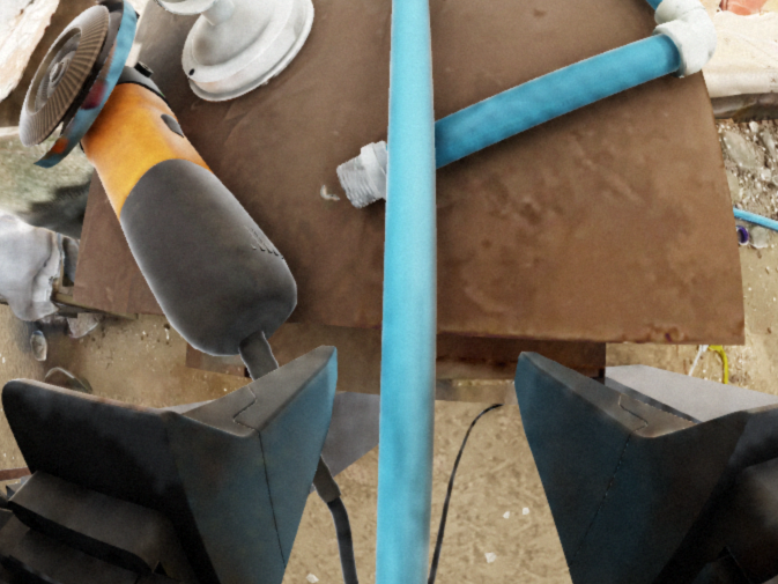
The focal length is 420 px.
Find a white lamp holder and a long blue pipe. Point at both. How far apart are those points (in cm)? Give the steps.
White lamp holder: pixel (231, 27), depth ≈ 23.1 cm
Long blue pipe: pixel (400, 453), depth ≈ 13.6 cm
Gap in the image plane ≈ 25.2 cm
Depth gap = 23.1 - 13.6 = 9.5 cm
Total distance = √(gap in the image plane² + depth gap²) = √(25.2² + 9.5²) = 26.9 cm
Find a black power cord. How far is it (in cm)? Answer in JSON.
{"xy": [343, 519], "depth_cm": 17.1}
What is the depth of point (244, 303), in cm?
16.8
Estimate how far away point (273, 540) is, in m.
0.06
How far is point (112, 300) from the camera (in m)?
0.27
